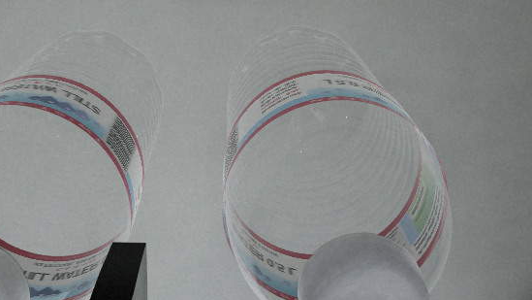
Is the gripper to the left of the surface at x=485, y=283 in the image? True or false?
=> true
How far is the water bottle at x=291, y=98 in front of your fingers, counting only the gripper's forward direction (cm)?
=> 6.2cm
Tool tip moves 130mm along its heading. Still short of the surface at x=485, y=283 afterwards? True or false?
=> true
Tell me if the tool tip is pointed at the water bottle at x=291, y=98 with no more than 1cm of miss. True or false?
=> false
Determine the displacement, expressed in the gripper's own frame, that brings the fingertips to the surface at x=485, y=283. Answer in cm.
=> right by 10.3cm, down by 10.4cm, forward by 18.8cm
